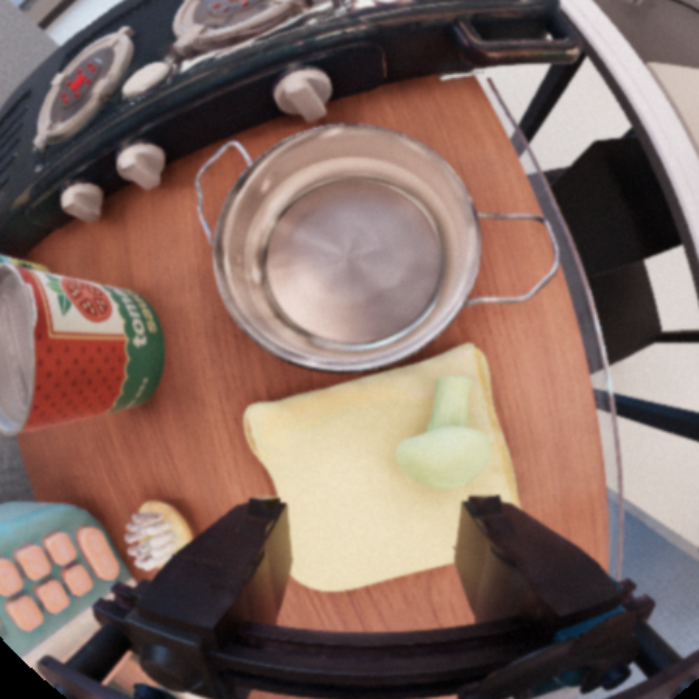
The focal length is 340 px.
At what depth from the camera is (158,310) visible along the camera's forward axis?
0.525 feet

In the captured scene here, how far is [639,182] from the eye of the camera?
0.296 meters

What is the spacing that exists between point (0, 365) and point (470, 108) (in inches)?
9.88

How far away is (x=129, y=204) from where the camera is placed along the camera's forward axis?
0.529 ft

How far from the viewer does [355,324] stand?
145 millimetres

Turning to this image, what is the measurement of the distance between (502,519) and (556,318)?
0.349 feet

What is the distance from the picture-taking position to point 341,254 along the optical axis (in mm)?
145

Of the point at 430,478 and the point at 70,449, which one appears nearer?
the point at 430,478

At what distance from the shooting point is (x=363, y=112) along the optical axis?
0.469 ft

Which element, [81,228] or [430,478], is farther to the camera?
[81,228]

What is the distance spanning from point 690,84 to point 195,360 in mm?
387

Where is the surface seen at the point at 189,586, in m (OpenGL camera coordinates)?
(-0.027, -0.041, -0.045)

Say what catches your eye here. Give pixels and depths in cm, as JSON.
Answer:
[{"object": "green toy vegetable", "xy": [442, 444], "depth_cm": 10.5}, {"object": "silver metal pot", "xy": [347, 256], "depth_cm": 14.5}, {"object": "yellow brush", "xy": [158, 544], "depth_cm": 12.7}, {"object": "black toy stove", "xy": [151, 52], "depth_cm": 11.5}, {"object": "red tomato can", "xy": [63, 324], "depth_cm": 9.5}]

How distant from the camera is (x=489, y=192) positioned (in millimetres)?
137

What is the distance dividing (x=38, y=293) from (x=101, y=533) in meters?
0.164

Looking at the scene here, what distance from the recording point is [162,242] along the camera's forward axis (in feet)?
0.520

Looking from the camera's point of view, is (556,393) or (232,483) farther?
(232,483)

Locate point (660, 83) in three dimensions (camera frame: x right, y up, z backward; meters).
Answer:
(0.216, 0.174, -0.112)
